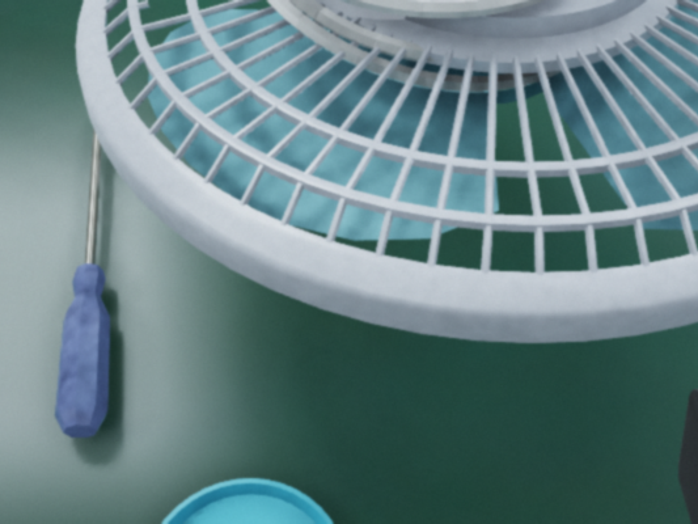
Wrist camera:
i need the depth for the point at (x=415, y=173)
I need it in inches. 8.6
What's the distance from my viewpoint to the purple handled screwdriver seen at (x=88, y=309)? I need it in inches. 11.8
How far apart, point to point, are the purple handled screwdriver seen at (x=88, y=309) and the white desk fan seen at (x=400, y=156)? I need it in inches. 5.6
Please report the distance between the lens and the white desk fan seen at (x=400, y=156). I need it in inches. 7.8
